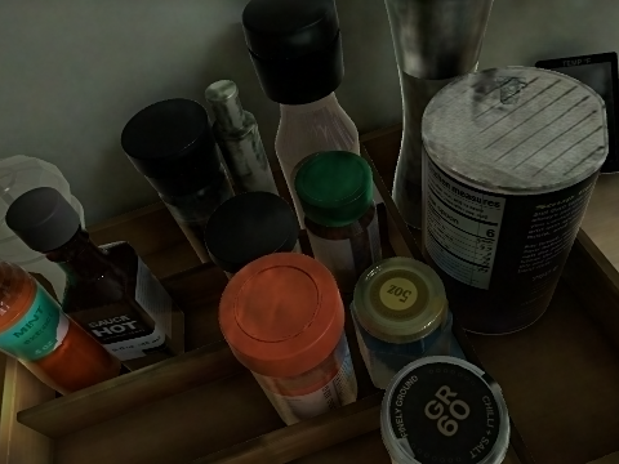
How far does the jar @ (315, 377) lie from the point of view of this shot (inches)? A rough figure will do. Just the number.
9
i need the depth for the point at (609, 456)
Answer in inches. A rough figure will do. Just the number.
9
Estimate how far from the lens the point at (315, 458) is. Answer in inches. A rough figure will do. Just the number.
12
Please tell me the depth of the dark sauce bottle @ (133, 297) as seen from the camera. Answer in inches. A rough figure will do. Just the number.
11
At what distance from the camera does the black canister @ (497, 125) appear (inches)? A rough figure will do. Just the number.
9
